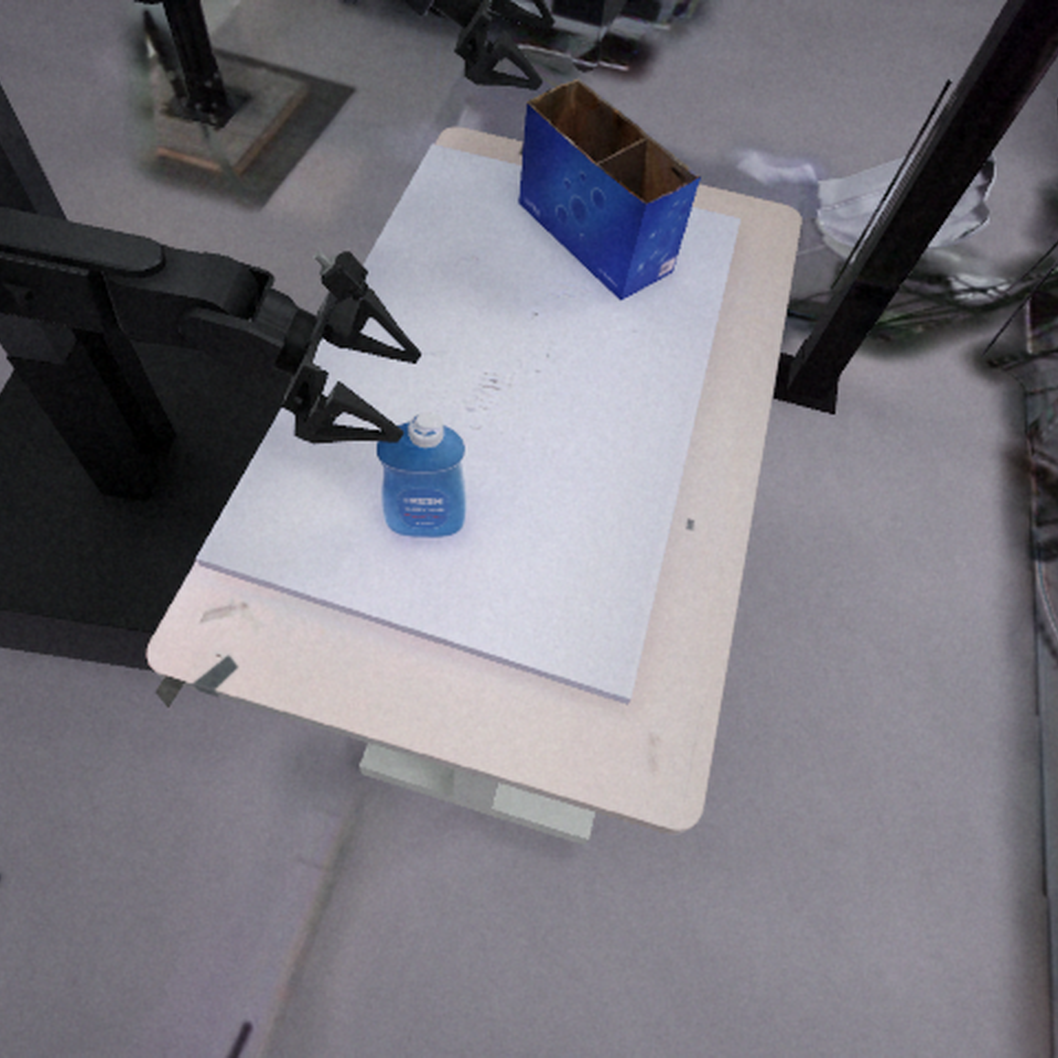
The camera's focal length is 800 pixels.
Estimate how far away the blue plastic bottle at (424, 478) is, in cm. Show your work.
True size ≈ 8.6 cm
Edges: (381, 481), (464, 477)
Apparent size = √((464 − 381)² + (481 − 477)²) = 83 px
Depth = focal length × true size ÷ apparent size = 800 × 8.6 ÷ 83 = 82.9 cm
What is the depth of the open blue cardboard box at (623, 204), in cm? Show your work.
True size ≈ 28.0 cm
Edges: (527, 112), (677, 255)
Apparent size = √((677 − 527)² + (255 − 112)²) = 207 px
Depth = focal length × true size ÷ apparent size = 800 × 28.0 ÷ 207 = 108.2 cm
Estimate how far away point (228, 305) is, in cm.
64.6
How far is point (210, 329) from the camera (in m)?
0.647
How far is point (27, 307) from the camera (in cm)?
66.3
